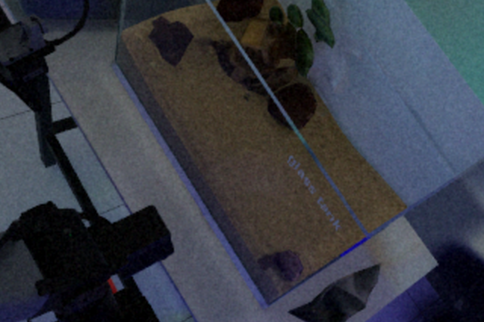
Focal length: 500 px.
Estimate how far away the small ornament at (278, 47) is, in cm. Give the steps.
True span ≈ 12.2 cm
Edges: (266, 18), (293, 81)
Apparent span = √((293 − 266)² + (81 − 18)²) = 69 px
Depth = focal length × true span / apparent span = 500 × 12.2 / 69 = 88.4 cm
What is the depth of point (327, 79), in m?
0.927
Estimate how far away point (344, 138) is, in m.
0.947
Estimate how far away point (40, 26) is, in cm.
55.3
